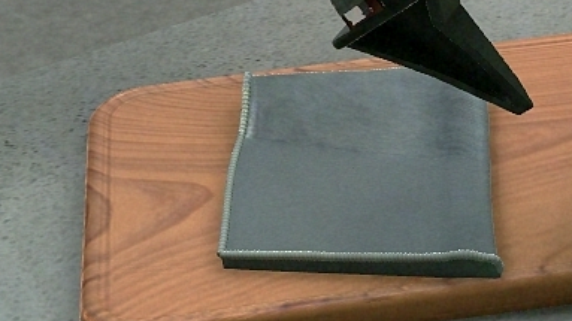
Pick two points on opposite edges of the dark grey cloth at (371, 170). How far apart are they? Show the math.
Physical span ≈ 13.6 cm
Opposite edges: (228, 165), (491, 175)
Apparent span = √((491 - 228)² + (175 - 165)²) = 263 px
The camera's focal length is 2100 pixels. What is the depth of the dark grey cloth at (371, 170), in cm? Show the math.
Distance = focal length · physical span / apparent span = 2100 · 13.6 / 263 = 108.6 cm
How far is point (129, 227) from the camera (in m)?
1.042
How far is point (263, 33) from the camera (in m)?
1.216
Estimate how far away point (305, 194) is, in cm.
103.9
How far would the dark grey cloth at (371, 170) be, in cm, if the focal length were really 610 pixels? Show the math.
Distance = focal length · physical span / apparent span = 610 · 13.6 / 263 = 31.5 cm
